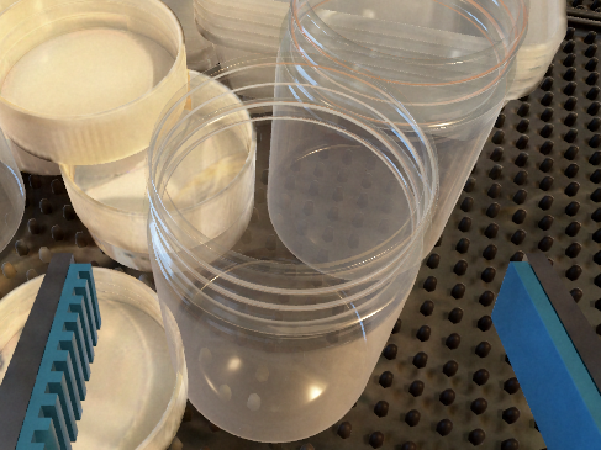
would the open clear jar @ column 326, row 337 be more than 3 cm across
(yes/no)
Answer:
yes
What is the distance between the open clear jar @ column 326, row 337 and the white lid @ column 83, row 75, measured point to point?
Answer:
Around 12.5 cm.
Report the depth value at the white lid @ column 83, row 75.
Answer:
About 20.7 cm from the camera.
